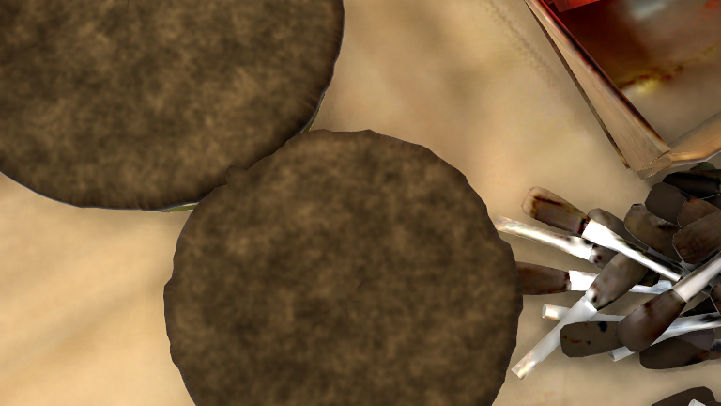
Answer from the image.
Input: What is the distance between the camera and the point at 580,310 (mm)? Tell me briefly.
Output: Roughly 178 mm.
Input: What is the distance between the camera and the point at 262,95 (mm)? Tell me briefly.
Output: Roughly 144 mm.
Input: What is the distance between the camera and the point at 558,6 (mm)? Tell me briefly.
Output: Roughly 185 mm.
